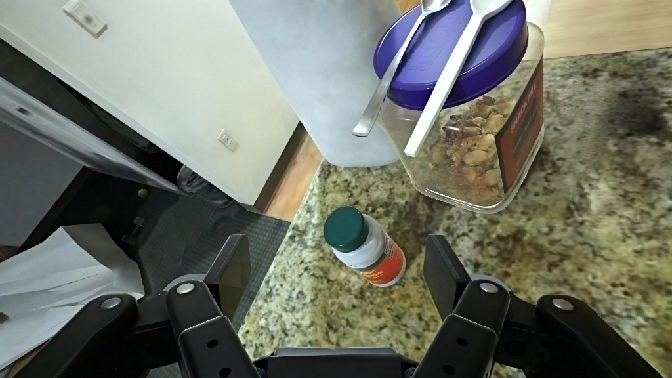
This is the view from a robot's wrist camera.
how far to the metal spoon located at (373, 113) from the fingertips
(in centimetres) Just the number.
12.5
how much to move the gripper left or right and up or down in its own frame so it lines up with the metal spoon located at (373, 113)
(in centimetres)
2.7 right, 4.2 up
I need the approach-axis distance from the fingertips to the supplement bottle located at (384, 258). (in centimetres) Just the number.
12.8
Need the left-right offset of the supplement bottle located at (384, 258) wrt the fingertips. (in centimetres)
4.5 right
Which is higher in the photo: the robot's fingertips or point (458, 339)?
the robot's fingertips
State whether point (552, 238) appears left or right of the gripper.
right
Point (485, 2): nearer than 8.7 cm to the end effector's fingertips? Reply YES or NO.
NO
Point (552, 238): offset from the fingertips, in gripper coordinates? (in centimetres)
19.8 right, 7.2 down, 12.8 forward
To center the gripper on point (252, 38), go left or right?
left
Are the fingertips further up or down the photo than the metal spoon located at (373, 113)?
down
